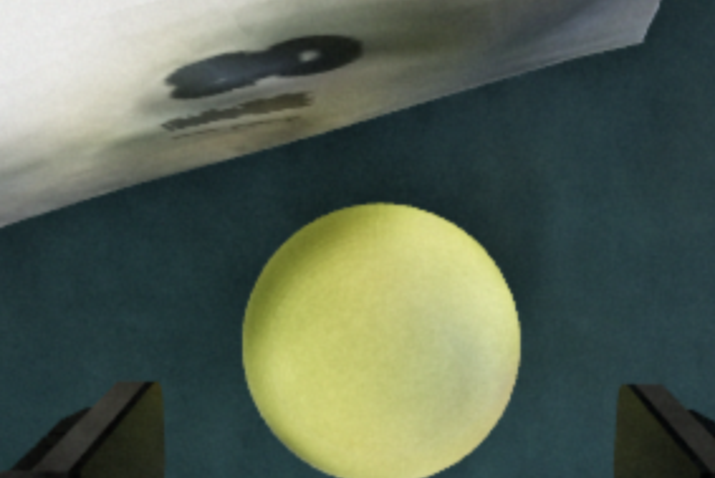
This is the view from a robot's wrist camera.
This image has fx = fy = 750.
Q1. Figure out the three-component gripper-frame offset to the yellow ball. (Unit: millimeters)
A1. To get to the yellow ball: 2 mm left, 17 mm up and 8 mm forward.

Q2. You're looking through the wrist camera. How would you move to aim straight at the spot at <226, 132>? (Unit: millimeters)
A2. It needs 39 mm left and 54 mm up.

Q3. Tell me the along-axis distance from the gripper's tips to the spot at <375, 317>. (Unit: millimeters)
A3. Approximately 8 mm.

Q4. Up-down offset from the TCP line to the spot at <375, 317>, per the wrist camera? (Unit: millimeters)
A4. 18 mm up relative to the gripper axis.

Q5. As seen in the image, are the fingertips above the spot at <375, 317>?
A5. No.

